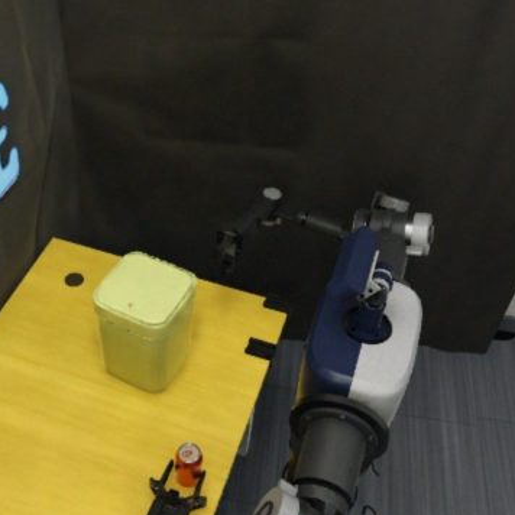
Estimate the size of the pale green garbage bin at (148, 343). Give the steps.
Physical span ≈ 35.3 cm
Edge pixels: (133, 386), (149, 256)
Span in pixels = √((149 - 133)² + (386 - 256)²) = 131 px
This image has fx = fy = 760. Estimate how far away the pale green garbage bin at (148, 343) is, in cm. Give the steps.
Distance = focal length · physical span / span in pixels = 760 · 35.3 / 131 = 204.8 cm
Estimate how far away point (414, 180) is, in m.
2.475
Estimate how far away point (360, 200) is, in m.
2.562
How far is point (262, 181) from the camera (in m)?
2.570
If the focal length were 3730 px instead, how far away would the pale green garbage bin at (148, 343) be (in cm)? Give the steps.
Distance = focal length · physical span / span in pixels = 3730 · 35.3 / 131 = 1005.1 cm
